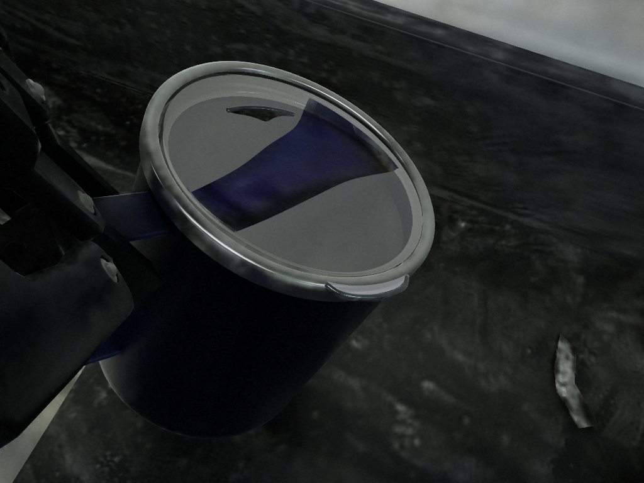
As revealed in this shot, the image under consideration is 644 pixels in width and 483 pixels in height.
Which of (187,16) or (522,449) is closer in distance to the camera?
(522,449)

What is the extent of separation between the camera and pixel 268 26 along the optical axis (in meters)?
0.28

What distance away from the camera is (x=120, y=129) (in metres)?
0.33

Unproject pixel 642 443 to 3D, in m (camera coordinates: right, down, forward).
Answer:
(0.160, 0.100, 0.268)

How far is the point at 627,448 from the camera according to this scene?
26.5cm

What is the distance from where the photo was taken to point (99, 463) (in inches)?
8.99

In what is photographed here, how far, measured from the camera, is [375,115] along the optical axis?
11.99 inches

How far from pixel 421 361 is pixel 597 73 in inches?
6.52

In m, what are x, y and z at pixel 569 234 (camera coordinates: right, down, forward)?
(0.152, -0.004, 0.330)

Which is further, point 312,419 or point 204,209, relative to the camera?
point 312,419

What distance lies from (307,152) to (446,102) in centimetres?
13.9

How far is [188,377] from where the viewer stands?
0.17m

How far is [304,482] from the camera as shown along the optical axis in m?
0.24

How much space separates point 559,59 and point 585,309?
0.14 meters

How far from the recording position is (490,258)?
12.53 inches

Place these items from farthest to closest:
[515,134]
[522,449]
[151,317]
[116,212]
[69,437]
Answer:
[515,134]
[522,449]
[69,437]
[151,317]
[116,212]

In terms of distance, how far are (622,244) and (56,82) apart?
37.0 cm
